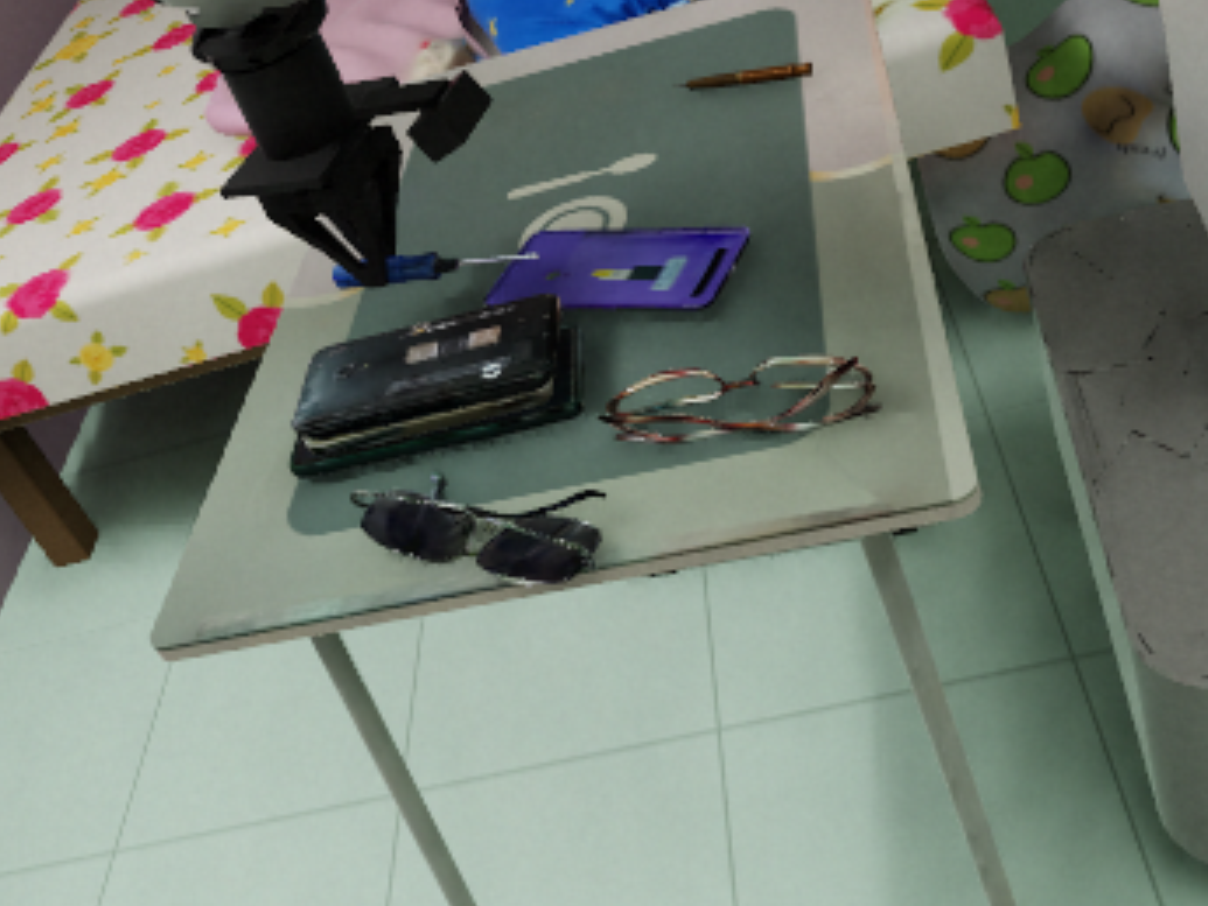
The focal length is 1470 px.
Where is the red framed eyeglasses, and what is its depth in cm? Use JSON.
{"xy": [674, 393], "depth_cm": 72.3}
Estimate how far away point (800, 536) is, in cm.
64.0
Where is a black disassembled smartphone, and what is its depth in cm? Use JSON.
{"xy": [530, 351], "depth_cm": 75.3}
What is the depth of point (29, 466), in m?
1.734
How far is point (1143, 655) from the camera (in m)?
0.891
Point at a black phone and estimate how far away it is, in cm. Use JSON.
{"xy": [568, 404], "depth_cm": 75.2}
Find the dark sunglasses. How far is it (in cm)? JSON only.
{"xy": [428, 529], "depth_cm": 72.1}
